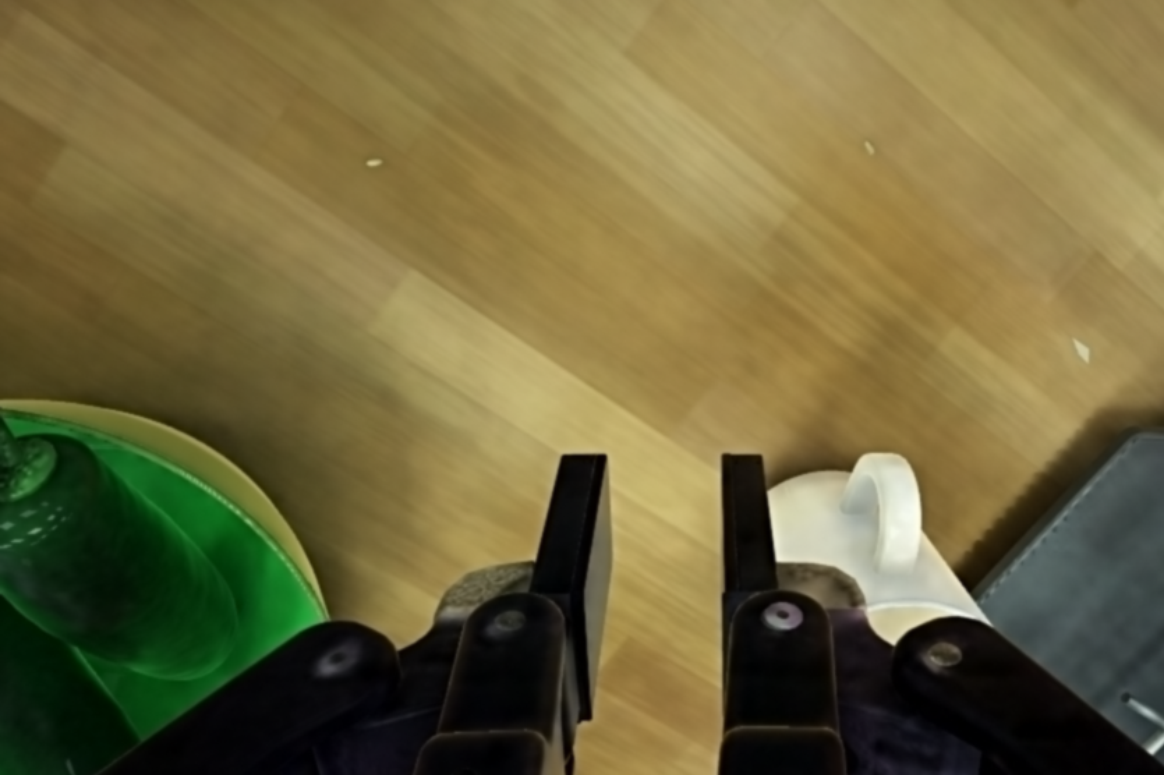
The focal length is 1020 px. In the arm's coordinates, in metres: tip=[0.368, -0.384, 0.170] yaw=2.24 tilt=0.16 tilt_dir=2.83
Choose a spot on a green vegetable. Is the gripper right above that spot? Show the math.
Green vegetable: pixel (50, 524)
Spot straight below the gripper: (622, 263)
Gap right in the picture ≈ -0.126 m
Gap up in the picture ≈ -0.028 m
Picture right, in the arm's axes = (cos(yaw), sin(yaw)) = (cos(2.24), sin(2.24)) = (-0.620, 0.784)
Picture up, in the arm's axes = (-sin(yaw), cos(yaw)) = (-0.784, -0.620)
Move = gap right * picture right + gap up * picture up = -0.126 * (-0.620, 0.784) + (-0.028) * (-0.784, -0.620) = (0.100, -0.081) m
Goal = tip + move = (0.368, -0.384) + (0.100, -0.081) = (0.468, -0.465) m
Distance to move = sqrt(0.100^2 + (-0.081)^2) = 0.129 m
Lined up (within 0.02 m)? 0.129 >= 0.02, so no
